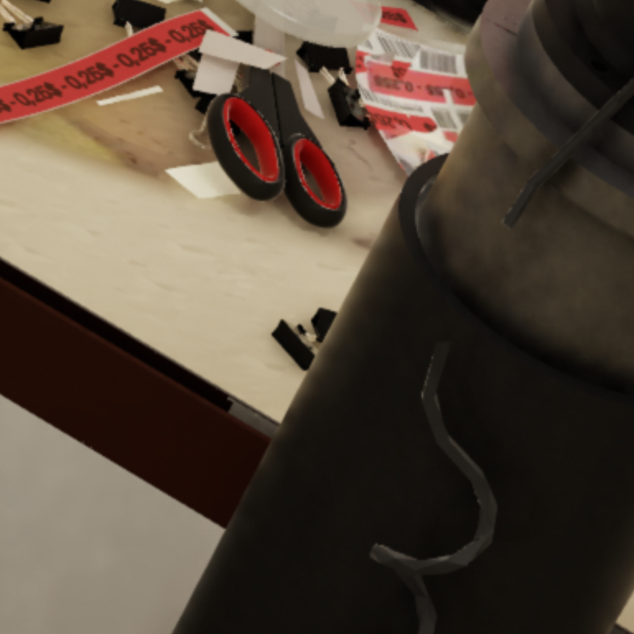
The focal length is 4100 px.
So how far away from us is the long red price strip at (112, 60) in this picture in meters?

Maybe 1.97 metres.

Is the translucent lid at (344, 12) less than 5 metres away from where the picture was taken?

Yes.

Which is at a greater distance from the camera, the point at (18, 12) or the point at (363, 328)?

The point at (18, 12).

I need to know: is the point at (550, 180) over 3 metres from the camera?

No.

